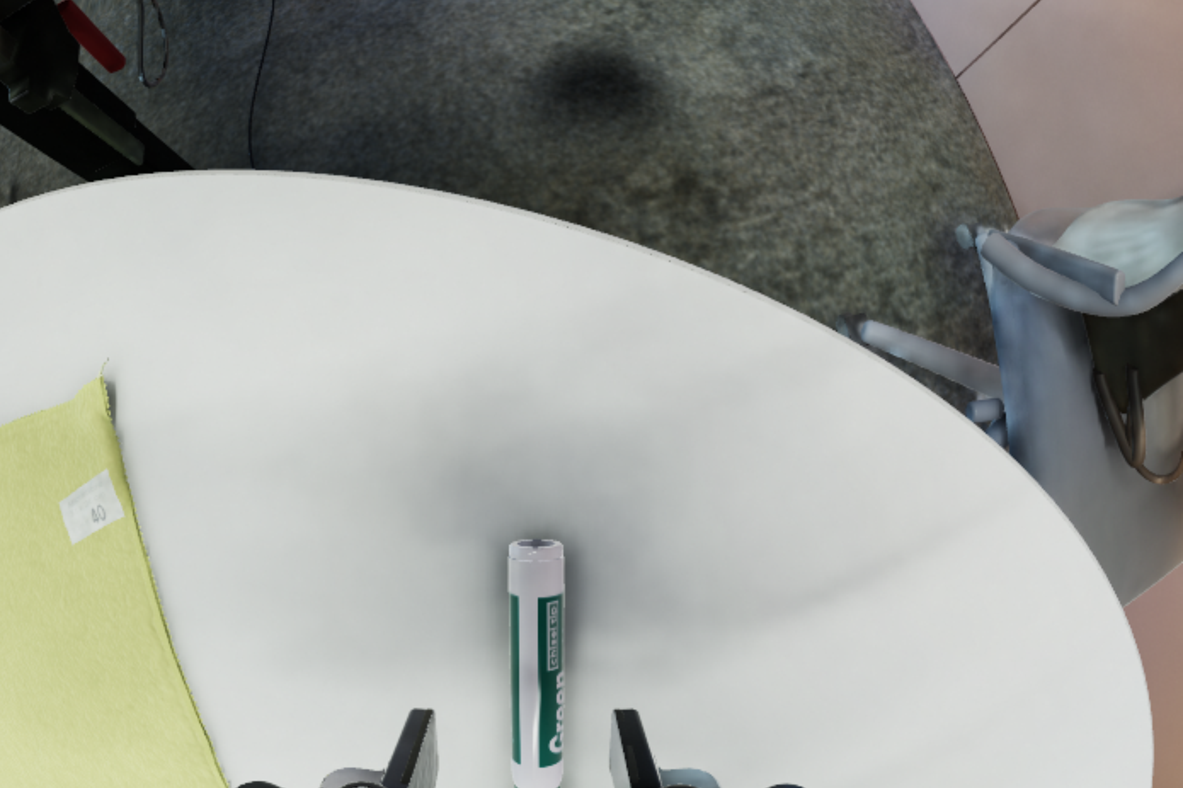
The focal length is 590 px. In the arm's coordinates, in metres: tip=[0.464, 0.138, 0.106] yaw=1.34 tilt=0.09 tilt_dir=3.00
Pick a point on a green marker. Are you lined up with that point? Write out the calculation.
Green marker: pixel (533, 734)
Where the gripper would land: (526, 682)
Offset right in the image ≈ 0.003 m
Offset up in the image ≈ -0.020 m
Image right, in the arm's axes = (cos(yaw), sin(yaw)) = (cos(1.34), sin(1.34)) = (0.229, 0.973)
Image up, in the arm's axes = (-sin(yaw), cos(yaw)) = (-0.973, 0.229)
Move = offset right × image right + offset up × image up = 0.003 × (0.229, 0.973) + (-0.020) × (-0.973, 0.229) = (0.020, -0.002) m
New position = tip + move = (0.464, 0.138) + (0.020, -0.002) = (0.484, 0.136) m
Distance to move = √(0.020² + (-0.002)²) = 0.02010 m
Lined up (within 0.02 m)? 0.02010 ≥ 0.02, so no
